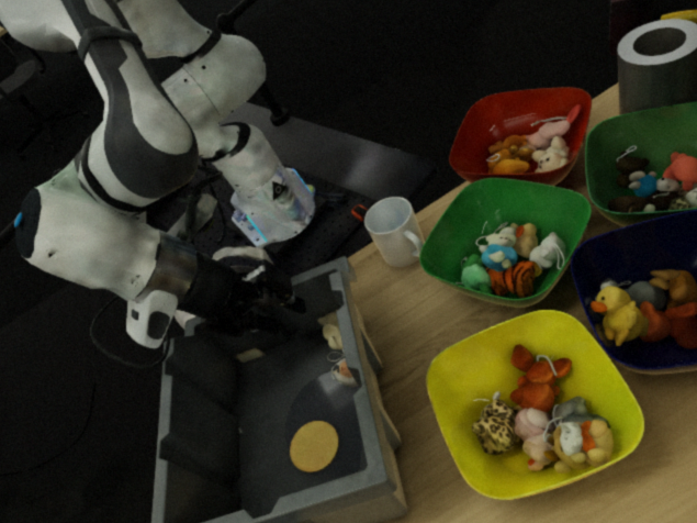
The Euclidean distance from the grey bin at x=211, y=478 to the white mug at x=395, y=218 measures 488 millimeters.
As for the orange-red plush toy at x=690, y=338 and the grey cylinder at x=659, y=80, the farther away is the grey cylinder.
In this image, the depth of the grey bin at x=211, y=478 is roughly 721 millimeters.
The Euclidean distance from the orange-red plush toy at x=690, y=338 to the grey cylinder at x=659, y=80 measures 354 millimeters.
